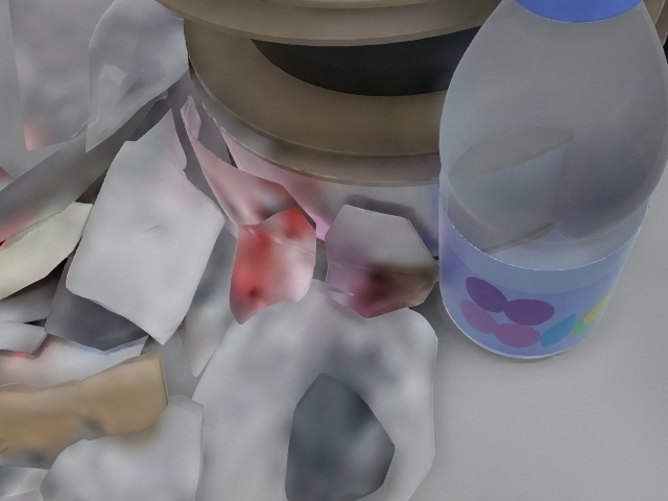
How far does the tan elongated scrap at (x=41, y=420) sit from the red angular scrap at (x=288, y=243)?

0.114 m

What's the depth of pixel (x=247, y=448) in this frame?

0.253 m

Not the pixel distance, the real one: how far is the clear bottle at (x=513, y=115) from the white angular scrap at (x=150, y=271)?

0.164 m

Please report the distance between the lens and the clear bottle at (x=513, y=115).

0.157 m

How far is the tan elongated scrap at (x=41, y=420) from where the picture was taken?

0.251 m

Can you estimate how far pixel (x=184, y=474) is from the maroon-stained grey scrap at (x=404, y=262)?

0.112 m

I want to know how far the red angular scrap at (x=288, y=243) is from the camera.

0.249 m

